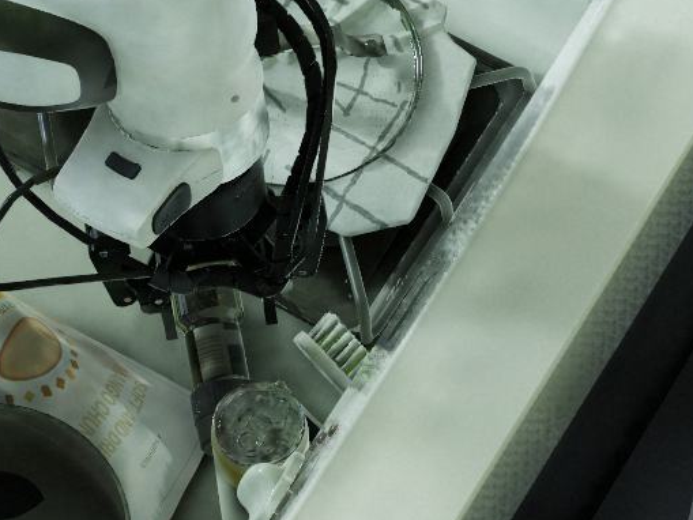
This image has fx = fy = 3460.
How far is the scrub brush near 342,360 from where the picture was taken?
It's about 2.11 metres away.

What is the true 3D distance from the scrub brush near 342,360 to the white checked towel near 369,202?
Somewhere around 0.10 metres.

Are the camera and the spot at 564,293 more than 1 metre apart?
Yes

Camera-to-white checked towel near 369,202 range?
The depth is 2.14 metres.

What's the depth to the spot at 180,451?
It's 2.11 metres away.

